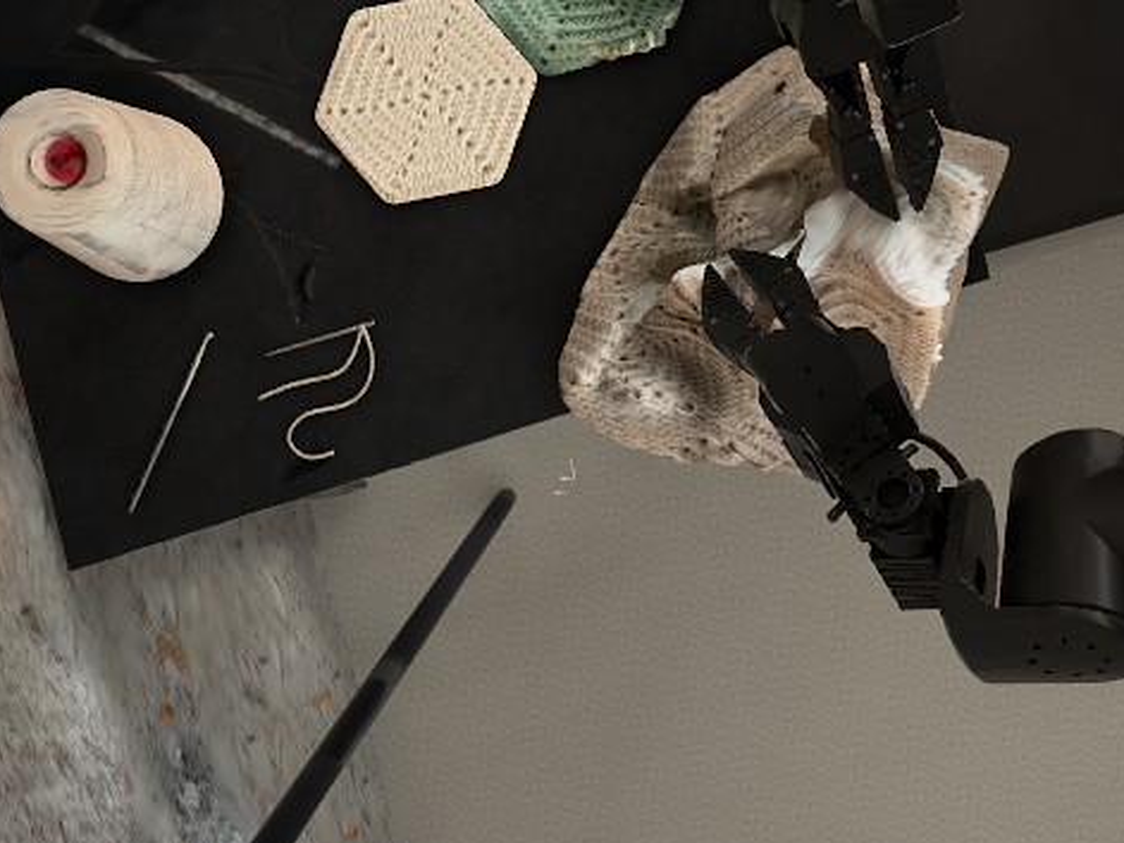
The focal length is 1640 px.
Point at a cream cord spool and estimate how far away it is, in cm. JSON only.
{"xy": [118, 163], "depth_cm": 108.5}
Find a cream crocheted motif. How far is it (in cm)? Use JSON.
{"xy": [390, 108], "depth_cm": 125.5}
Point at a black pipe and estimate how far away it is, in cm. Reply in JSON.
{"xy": [318, 765], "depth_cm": 120.5}
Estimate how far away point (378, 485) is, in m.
1.989
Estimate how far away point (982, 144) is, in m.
1.221
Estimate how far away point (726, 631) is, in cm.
198.1
